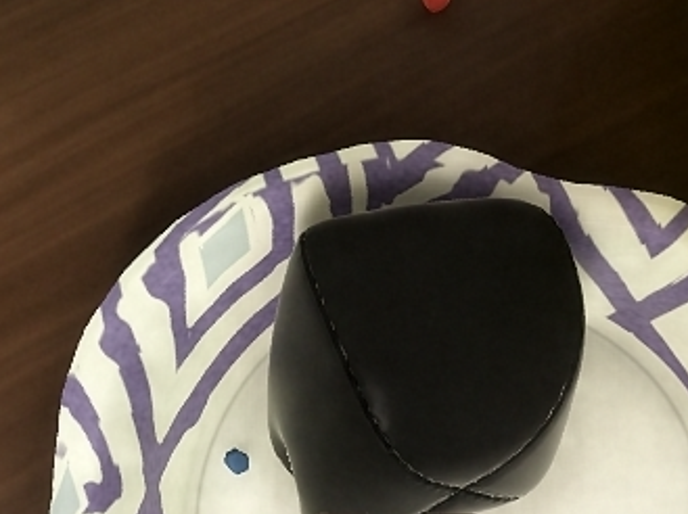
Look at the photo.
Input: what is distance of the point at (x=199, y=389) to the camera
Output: The camera is 259 mm from the point at (x=199, y=389).
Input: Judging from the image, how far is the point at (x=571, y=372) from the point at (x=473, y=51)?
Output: It's about 81 mm.
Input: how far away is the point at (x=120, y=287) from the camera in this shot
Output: The depth is 239 mm.
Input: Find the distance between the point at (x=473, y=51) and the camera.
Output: 278 mm.
